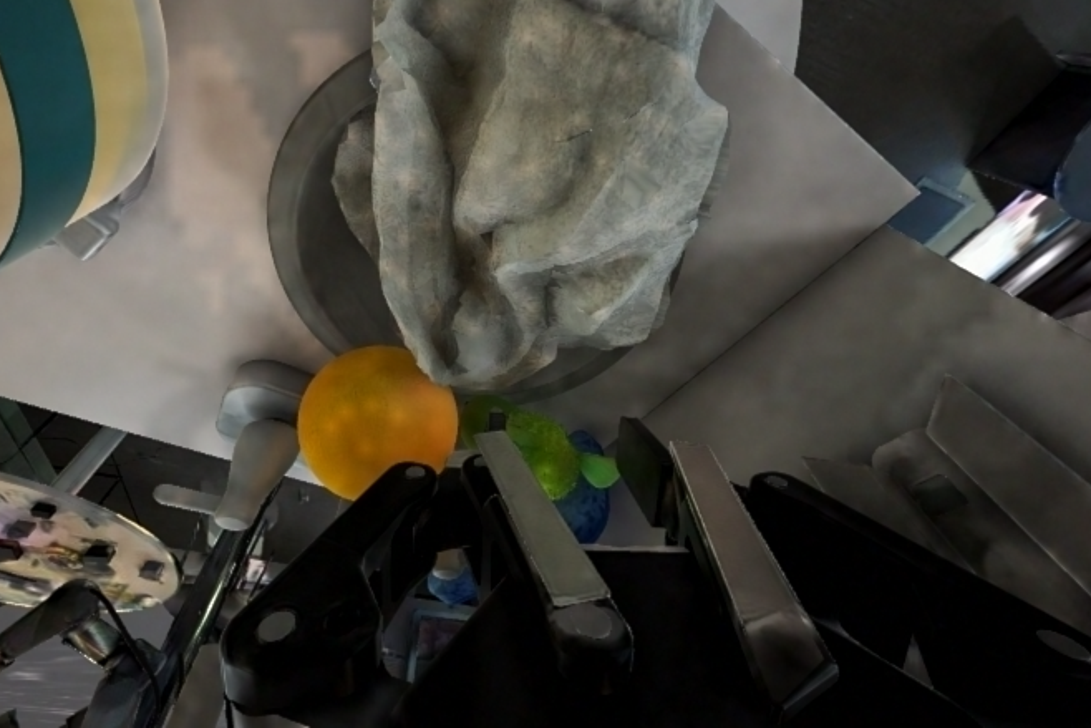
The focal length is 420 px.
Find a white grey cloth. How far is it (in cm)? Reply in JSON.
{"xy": [569, 50], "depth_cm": 10.1}
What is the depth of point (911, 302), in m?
0.14
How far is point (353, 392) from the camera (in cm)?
15.0
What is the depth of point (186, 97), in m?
0.13
